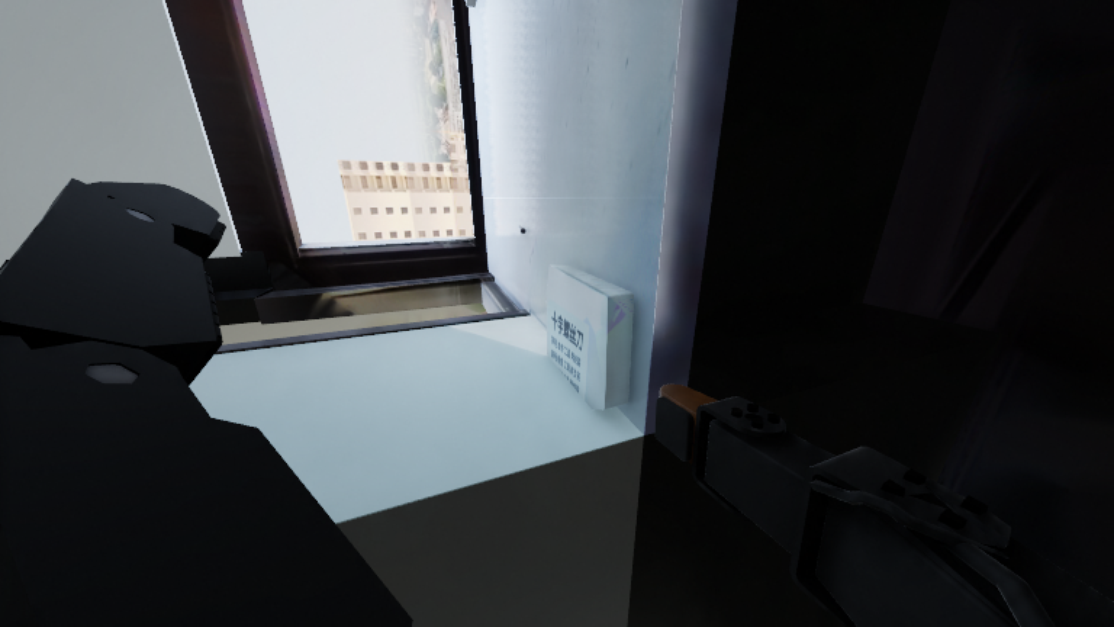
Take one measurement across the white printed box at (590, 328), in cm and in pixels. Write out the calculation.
Physical size ≈ 11.4 cm
Edge pixels: (590, 274), (590, 406)
Size in pixels = 406 - 274 = 132 px
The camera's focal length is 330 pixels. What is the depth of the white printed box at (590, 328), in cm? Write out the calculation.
Distance from the camera = focal length * physical size / size in pixels = 330 * 11.4 / 132 = 28.5 cm
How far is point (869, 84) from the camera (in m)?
0.434
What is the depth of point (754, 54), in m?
0.362
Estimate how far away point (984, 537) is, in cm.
6.9
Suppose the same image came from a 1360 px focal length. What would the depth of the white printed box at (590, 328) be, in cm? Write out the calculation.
Distance from the camera = focal length * physical size / size in pixels = 1360 * 11.4 / 132 = 117.5 cm
